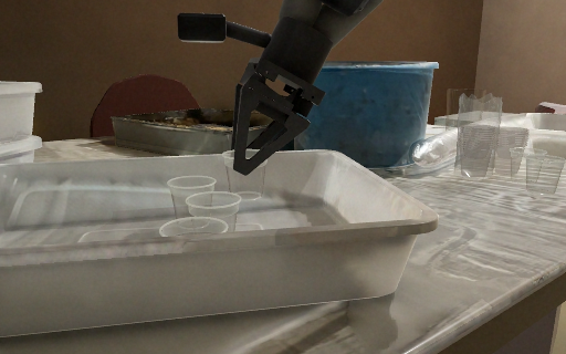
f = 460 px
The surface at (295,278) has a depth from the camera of 11.4 in.
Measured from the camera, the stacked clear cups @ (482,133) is 24.3 in away.
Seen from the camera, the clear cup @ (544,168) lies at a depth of 22.2 in.
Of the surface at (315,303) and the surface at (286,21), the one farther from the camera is the surface at (286,21).
